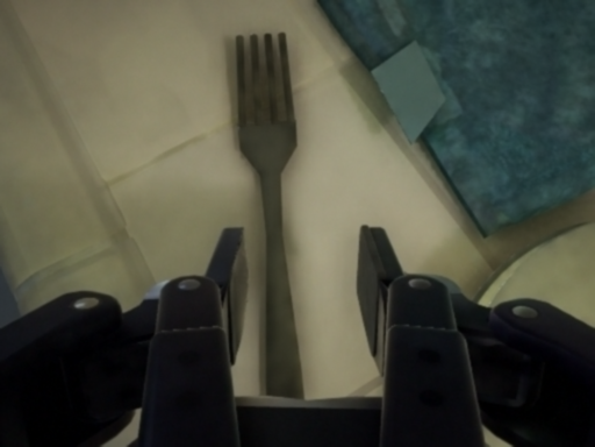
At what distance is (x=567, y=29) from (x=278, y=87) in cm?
11.9

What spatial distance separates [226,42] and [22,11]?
0.091 metres

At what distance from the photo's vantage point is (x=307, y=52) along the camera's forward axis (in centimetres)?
21.4

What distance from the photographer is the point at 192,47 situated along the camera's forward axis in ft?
0.705

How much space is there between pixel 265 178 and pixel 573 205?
0.377ft

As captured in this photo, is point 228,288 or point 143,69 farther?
point 143,69

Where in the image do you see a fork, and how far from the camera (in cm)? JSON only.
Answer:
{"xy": [262, 151], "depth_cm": 19.4}

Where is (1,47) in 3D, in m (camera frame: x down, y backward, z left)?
(-0.074, -0.215, 0.124)

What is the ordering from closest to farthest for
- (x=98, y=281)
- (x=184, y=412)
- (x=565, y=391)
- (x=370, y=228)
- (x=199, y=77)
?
(x=184, y=412) → (x=565, y=391) → (x=370, y=228) → (x=98, y=281) → (x=199, y=77)

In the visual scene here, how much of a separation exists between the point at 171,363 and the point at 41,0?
8.41 inches

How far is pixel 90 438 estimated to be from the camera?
3.75 inches

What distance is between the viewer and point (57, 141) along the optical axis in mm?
200

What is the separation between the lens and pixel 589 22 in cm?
20.5

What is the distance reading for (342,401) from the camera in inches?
2.98

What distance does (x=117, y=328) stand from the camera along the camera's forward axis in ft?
0.320

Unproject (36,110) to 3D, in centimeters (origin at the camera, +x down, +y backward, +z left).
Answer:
(-4.5, -20.5, 10.4)

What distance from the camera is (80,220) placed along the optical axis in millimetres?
189

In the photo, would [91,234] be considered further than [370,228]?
Yes
